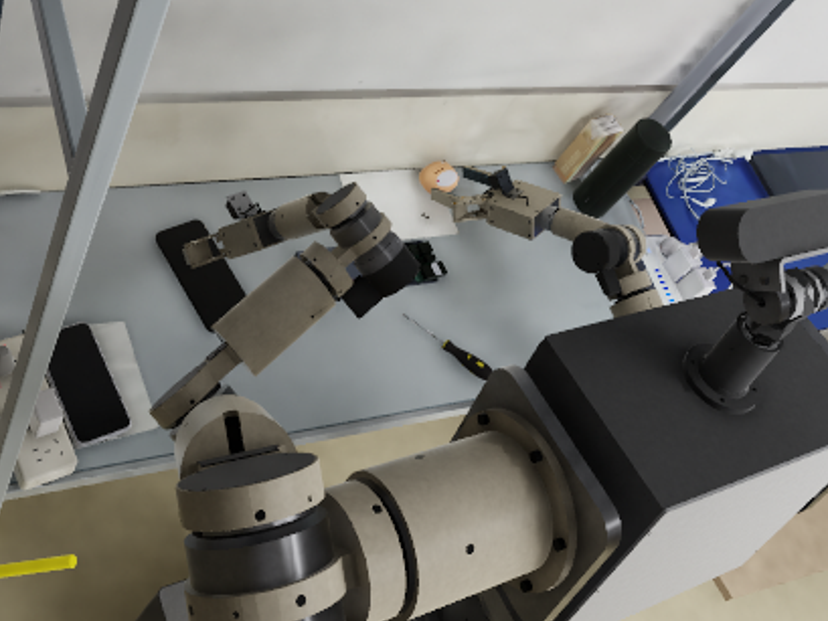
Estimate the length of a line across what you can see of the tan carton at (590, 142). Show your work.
True span ≈ 14.0 cm
Endpoints: (560, 177), (614, 117)
Span in the image = sqrt((614 - 560)^2 + (177 - 117)^2) = 81 px
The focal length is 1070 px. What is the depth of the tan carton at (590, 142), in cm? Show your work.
Distance = focal length * true span / span in the image = 1070 * 14.0 / 81 = 184.9 cm
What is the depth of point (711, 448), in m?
0.888
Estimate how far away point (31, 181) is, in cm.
141.1
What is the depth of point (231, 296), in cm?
144.4
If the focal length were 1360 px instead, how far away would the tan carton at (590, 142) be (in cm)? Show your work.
Distance = focal length * true span / span in the image = 1360 * 14.0 / 81 = 235.1 cm
